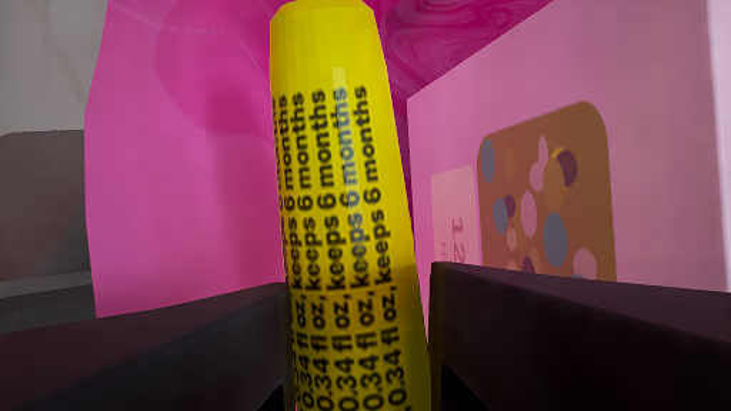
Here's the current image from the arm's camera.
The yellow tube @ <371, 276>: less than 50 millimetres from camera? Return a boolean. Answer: false
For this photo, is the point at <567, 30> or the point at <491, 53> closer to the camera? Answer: the point at <567, 30>
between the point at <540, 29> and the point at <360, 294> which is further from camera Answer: the point at <540, 29>
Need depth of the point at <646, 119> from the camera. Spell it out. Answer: ninety-one millimetres
